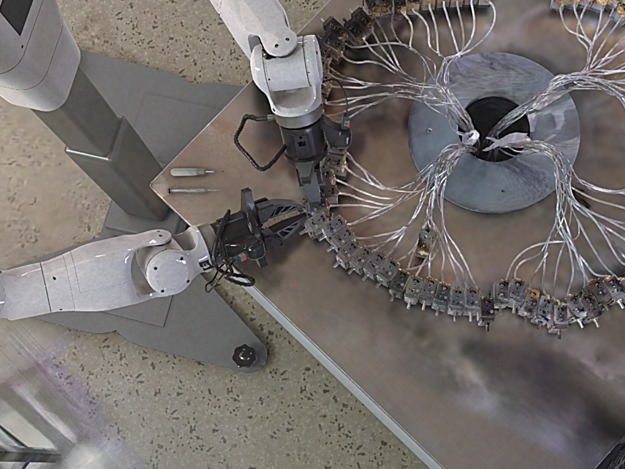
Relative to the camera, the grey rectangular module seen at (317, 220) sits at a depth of 5.1 feet.
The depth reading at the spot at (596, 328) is 5.0 feet.
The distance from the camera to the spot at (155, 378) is 8.2 feet.
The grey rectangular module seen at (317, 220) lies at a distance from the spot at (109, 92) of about 4.4 feet.
